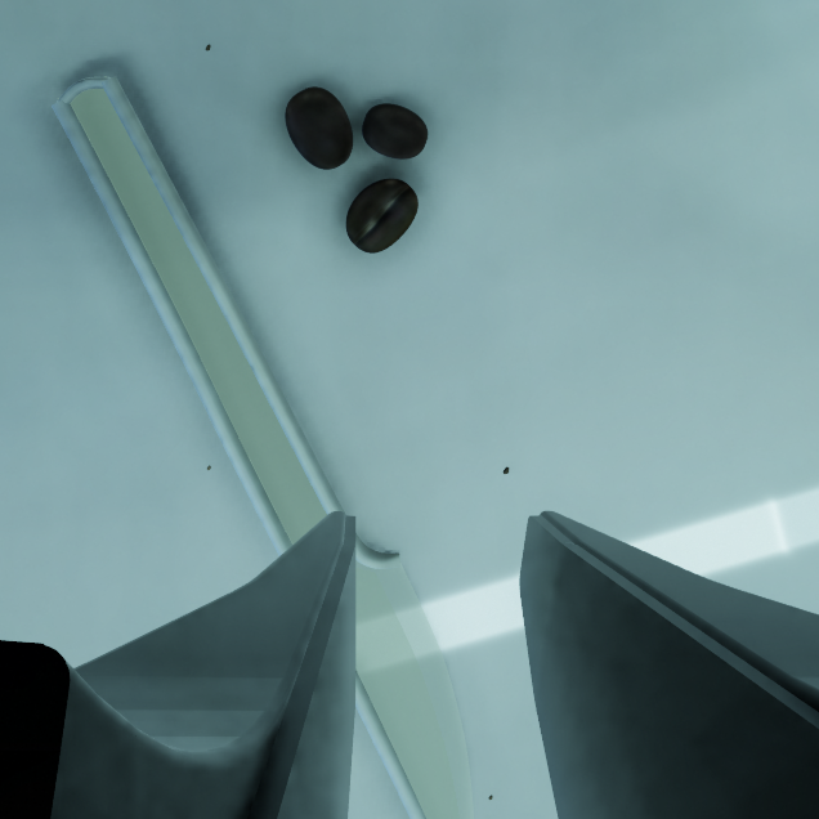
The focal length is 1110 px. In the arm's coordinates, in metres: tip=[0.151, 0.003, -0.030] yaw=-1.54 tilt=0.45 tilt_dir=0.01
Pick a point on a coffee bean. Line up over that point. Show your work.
Coffee bean: at (377, 225)
Spot straight below the gripper: (409, 374)
Gap right in the image ≈ -0.005 m
Gap up in the image ≈ 0.024 m
Image right, in the arm's axes = (cos(yaw), sin(yaw)) = (cos(-1.54), sin(-1.54)) = (0.031, -1.000)
Image up, in the arm's axes = (-sin(yaw), cos(yaw)) = (1.000, 0.031)
Move = gap right × image right + gap up × image up = -0.005 × (0.031, -1.000) + 0.024 × (1.000, 0.031) = (0.024, 0.006) m
Goal = tip + move = (0.151, 0.003) + (0.024, 0.006) = (0.175, 0.009) m
Length of the move = √(0.024² + 0.006²) = 0.025 m
Lined up to begin with (within 0.02 m)? 0.025 ≥ 0.02, so no
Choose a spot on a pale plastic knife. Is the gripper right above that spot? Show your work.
Pale plastic knife: at (162, 225)
Spot straight below the gripper: (409, 374)
Gap right in the image ≈ -0.037 m
Gap up in the image ≈ 0.024 m
Image right, in the arm's axes = (cos(yaw), sin(yaw)) = (cos(-1.54), sin(-1.54)) = (0.031, -1.000)
Image up, in the arm's axes = (-sin(yaw), cos(yaw)) = (1.000, 0.031)
Move = gap right × image right + gap up × image up = -0.037 × (0.031, -1.000) + 0.024 × (1.000, 0.031) = (0.023, 0.038) m
Goal = tip + move = (0.151, 0.003) + (0.023, 0.038) = (0.174, 0.041) m
Length of the move = √(0.023² + 0.038²) = 0.044 m
Lined up (within 0.02 m)? 0.044 ≥ 0.02, so no
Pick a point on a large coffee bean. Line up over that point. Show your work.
Large coffee bean: at (322, 147)
Spot straight below the gripper: (409, 374)
Gap right in the image ≈ -0.013 m
Gap up in the image ≈ 0.036 m
Image right, in the arm's axes = (cos(yaw), sin(yaw)) = (cos(-1.54), sin(-1.54)) = (0.031, -1.000)
Image up, in the arm's axes = (-sin(yaw), cos(yaw)) = (1.000, 0.031)
Move = gap right × image right + gap up × image up = -0.013 × (0.031, -1.000) + 0.036 × (1.000, 0.031) = (0.036, 0.014) m
Goal = tip + move = (0.151, 0.003) + (0.036, 0.014) = (0.187, 0.017) m
Length of the move = √(0.036² + 0.014²) = 0.039 m
Lined up to begin with (within 0.02 m)? 0.039 ≥ 0.02, so no
